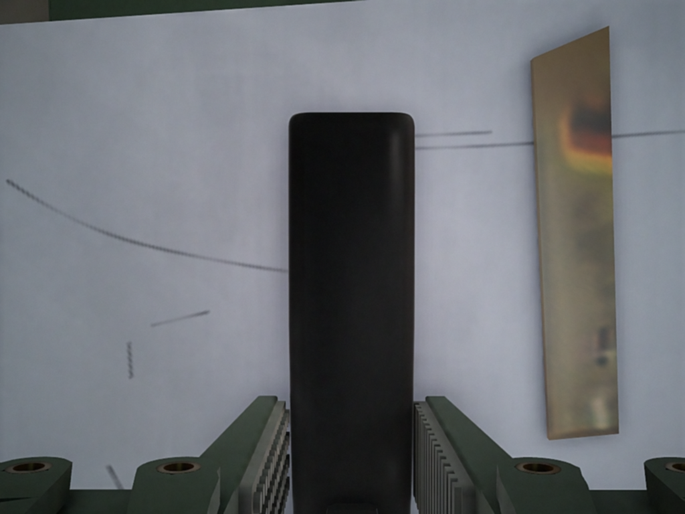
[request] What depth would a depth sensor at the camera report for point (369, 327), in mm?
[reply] 171 mm from the camera.
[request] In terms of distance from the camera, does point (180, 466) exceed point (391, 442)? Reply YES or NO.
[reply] NO
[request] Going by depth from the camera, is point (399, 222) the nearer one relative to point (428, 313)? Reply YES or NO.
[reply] YES
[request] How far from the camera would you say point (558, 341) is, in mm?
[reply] The camera is 206 mm from point (558, 341).
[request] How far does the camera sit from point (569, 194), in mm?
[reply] Depth: 205 mm.
